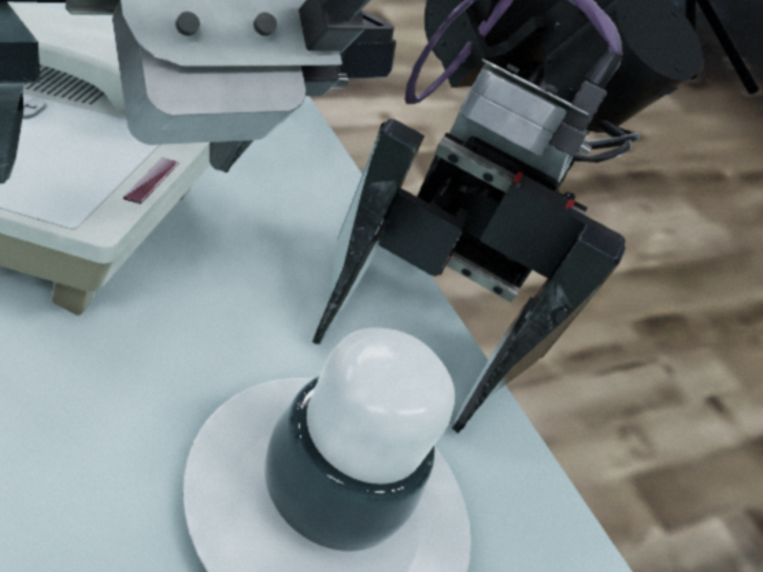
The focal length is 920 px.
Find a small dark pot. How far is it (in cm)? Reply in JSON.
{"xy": [307, 479], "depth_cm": 38.3}
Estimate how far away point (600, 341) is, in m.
1.691
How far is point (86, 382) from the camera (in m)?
0.439
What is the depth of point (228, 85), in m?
0.225
